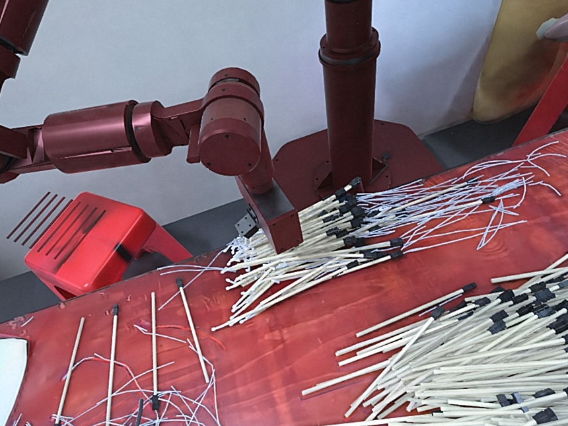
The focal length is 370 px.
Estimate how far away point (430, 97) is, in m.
1.472
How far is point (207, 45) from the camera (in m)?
1.108
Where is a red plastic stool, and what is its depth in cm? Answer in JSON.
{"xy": [94, 255], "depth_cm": 103.0}
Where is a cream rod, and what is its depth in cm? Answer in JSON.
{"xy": [472, 286], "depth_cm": 55.6}
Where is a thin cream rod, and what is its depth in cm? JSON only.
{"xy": [349, 266], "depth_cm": 61.9}
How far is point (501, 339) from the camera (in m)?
0.482
